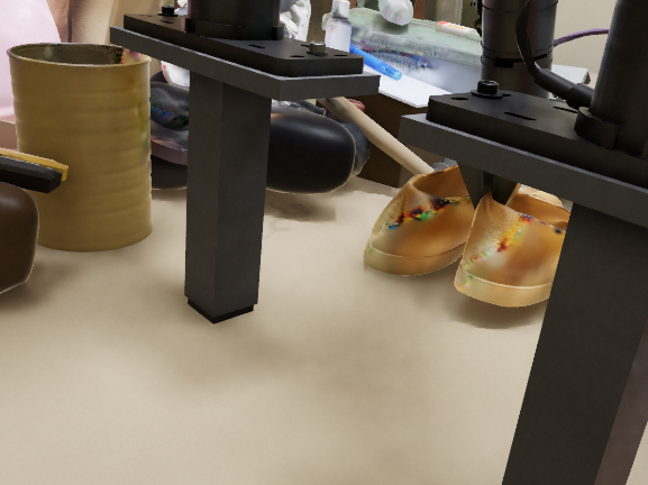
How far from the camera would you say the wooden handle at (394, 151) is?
around 32.7 inches
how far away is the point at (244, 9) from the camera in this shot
around 17.5 inches
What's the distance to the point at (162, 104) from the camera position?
around 29.1 inches
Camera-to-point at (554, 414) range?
around 12.4 inches
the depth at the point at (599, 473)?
around 12.0 inches
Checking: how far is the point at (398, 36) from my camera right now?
around 37.4 inches
